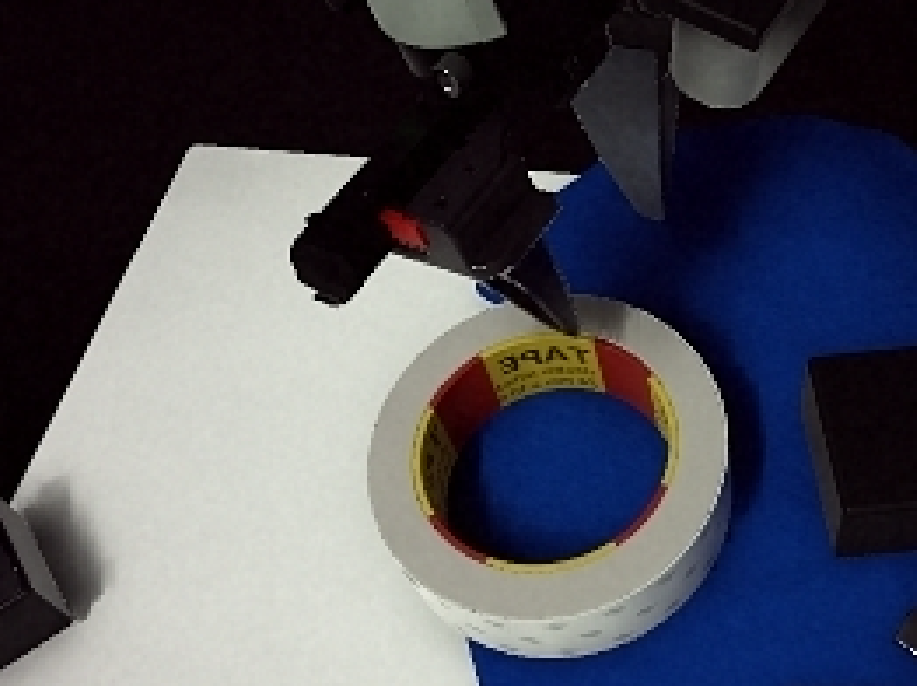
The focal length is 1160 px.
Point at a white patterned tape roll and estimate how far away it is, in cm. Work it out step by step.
Location: (453, 393)
Opposite edges: (368, 476), (731, 476)
Span in the image = 731 - 368 = 363 px
True span ~ 11.3 cm
Depth = focal length * true span / span in the image = 1160 * 11.3 / 363 = 36.1 cm
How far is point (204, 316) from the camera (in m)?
0.459
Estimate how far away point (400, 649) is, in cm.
37.5
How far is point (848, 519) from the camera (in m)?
0.337
